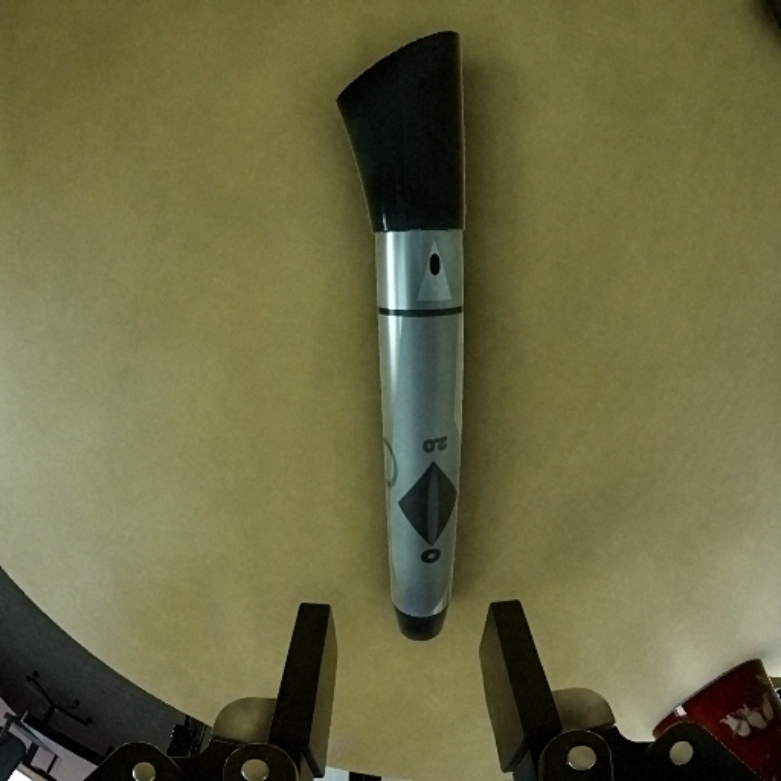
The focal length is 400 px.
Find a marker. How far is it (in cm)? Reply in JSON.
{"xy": [430, 411], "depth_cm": 6.8}
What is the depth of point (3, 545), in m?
0.11
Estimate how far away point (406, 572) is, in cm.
8.2
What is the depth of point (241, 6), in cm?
5.5
